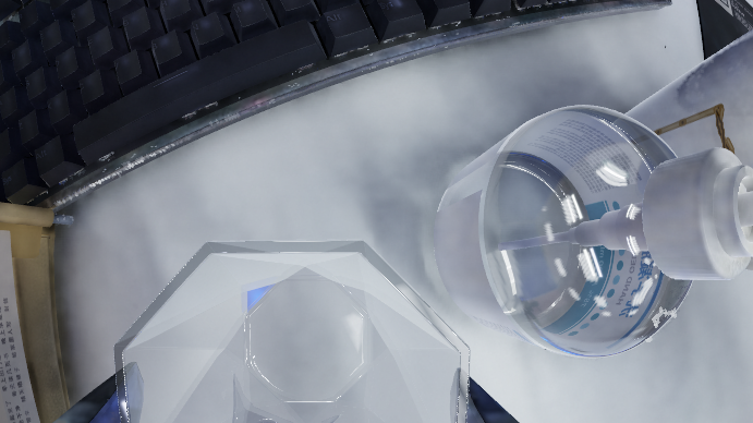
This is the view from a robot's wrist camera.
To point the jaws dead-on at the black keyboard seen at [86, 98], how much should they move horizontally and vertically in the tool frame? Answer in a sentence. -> Go 9.5 centimeters to the left and 7.0 centimeters up.
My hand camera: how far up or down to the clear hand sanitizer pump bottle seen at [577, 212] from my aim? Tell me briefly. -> 4.8 centimeters up in the tool frame.
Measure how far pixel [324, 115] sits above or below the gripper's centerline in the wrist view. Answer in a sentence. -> Moving 5.0 centimeters up aligns it.
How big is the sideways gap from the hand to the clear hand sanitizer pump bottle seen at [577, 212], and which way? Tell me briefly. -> Approximately 7.3 centimeters to the right.
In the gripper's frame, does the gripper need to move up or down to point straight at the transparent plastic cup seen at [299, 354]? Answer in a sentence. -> For pointing at the transparent plastic cup seen at [299, 354], the required vertical shift in the gripper's own frame is down.
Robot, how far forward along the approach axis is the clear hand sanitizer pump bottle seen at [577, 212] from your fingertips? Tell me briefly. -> Close to 0.8 centimeters.
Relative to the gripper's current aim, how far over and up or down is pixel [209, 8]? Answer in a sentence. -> Adjust 4.1 centimeters to the left and 10.3 centimeters up.
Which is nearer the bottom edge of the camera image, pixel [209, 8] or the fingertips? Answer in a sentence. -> The fingertips are nearer the bottom of the camera image than pixel [209, 8].
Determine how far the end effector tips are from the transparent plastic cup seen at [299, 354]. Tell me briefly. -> About 7.3 centimeters from the transparent plastic cup seen at [299, 354].
